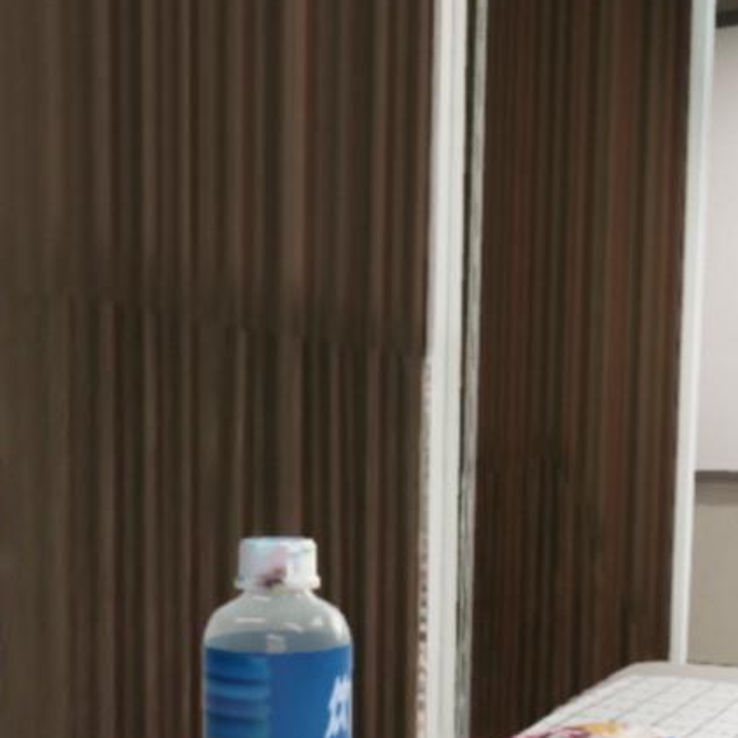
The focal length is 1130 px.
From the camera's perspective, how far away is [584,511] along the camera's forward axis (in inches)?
60.78

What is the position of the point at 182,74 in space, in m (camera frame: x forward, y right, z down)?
(0.742, -0.112, -0.175)

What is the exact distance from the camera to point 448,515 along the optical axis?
100.9 centimetres

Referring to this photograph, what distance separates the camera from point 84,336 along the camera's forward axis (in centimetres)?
65.8

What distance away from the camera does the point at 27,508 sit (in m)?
0.612

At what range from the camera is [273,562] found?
1.460 feet

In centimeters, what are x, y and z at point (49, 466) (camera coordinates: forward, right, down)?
(62.7, -17.3, 5.5)

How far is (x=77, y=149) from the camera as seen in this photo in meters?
0.665

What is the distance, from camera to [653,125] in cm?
166.0

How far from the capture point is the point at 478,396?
4.719ft

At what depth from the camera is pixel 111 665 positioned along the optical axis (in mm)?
654
